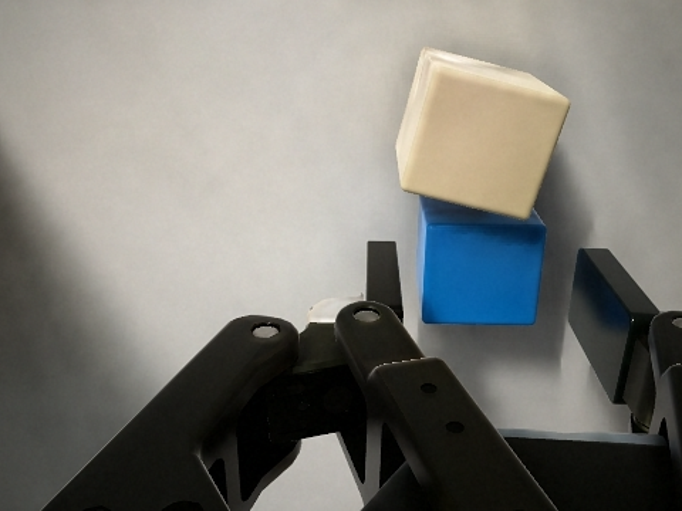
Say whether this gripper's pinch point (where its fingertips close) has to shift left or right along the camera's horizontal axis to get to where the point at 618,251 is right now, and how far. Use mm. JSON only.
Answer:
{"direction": "right", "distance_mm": 45}

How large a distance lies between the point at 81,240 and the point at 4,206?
2.3cm

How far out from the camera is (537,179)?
0.15 m

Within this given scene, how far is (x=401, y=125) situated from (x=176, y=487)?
12.1 centimetres

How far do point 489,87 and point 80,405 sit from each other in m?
0.17

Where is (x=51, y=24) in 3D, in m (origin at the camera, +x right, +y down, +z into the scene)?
(-0.075, -0.060, 0.177)

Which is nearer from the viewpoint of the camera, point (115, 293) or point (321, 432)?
point (321, 432)

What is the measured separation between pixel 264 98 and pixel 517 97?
7.2 centimetres

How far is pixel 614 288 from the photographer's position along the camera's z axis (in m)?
0.14

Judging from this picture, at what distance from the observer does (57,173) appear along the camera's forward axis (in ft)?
0.63

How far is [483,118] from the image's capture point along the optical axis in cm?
14.1

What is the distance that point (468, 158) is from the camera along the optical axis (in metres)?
0.14

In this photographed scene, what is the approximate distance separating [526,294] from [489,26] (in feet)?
0.23

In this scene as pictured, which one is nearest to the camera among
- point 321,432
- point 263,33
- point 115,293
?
point 321,432

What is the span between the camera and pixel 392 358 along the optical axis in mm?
111

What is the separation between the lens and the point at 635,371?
5.18 inches

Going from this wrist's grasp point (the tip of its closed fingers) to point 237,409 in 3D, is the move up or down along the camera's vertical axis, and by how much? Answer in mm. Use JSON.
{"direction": "down", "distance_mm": 18}

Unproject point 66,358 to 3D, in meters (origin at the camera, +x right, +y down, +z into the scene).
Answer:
(-0.088, 0.033, 0.217)

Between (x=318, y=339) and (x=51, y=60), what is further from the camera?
(x=51, y=60)

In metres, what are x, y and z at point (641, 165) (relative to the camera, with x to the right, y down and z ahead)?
(0.083, -0.025, 0.184)

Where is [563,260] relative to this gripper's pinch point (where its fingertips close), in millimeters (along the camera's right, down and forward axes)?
(29, -4, 25)

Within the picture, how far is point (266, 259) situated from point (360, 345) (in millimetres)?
91

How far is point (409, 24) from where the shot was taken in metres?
0.17

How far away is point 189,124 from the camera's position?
0.19m

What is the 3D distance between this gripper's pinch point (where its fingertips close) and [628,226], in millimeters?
52

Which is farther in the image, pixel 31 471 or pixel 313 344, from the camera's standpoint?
pixel 31 471

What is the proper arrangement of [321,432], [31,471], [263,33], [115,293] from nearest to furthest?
[321,432], [263,33], [115,293], [31,471]
